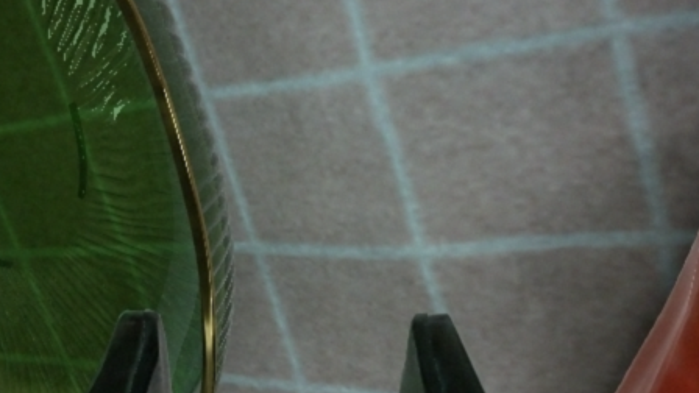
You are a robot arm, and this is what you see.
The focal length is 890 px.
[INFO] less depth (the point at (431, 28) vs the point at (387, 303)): The point at (431, 28).
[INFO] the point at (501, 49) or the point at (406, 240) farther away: The point at (406, 240).
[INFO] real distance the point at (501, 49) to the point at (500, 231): 0.038 meters.
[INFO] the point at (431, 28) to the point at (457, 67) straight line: 0.009 meters.
